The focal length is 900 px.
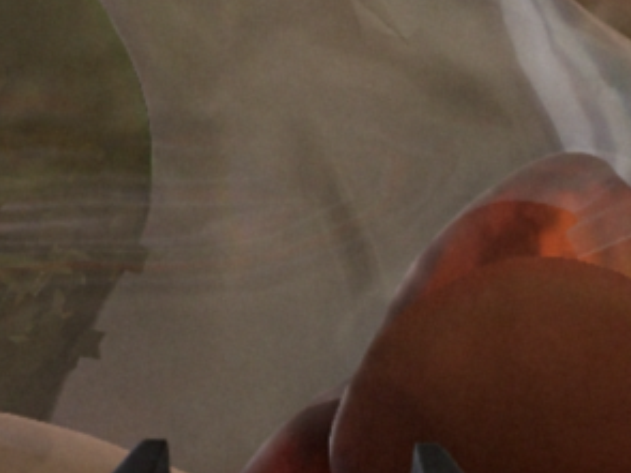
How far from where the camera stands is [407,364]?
16.2 cm

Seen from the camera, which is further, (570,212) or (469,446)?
(570,212)

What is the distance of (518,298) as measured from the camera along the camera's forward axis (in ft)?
0.53

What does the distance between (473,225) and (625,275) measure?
30 mm

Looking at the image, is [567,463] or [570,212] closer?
[567,463]

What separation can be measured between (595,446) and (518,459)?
1.4cm

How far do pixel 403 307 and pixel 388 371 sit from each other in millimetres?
13

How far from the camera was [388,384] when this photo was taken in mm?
164

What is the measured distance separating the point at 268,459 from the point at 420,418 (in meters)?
0.04

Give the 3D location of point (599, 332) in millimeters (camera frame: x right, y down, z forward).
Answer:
(50, 17, 161)

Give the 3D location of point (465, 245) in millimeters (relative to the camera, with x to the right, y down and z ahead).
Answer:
(29, 2, 176)

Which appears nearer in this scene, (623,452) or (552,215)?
(623,452)

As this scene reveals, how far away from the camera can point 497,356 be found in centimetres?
15.7

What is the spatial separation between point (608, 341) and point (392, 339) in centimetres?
3.8

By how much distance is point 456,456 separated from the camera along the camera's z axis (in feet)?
0.52

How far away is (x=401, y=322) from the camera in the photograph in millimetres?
168

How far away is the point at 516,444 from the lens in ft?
0.51

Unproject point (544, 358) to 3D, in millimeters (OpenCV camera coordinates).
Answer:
(39, 21, 157)

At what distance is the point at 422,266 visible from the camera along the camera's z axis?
0.18 meters

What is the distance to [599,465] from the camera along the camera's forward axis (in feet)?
0.52
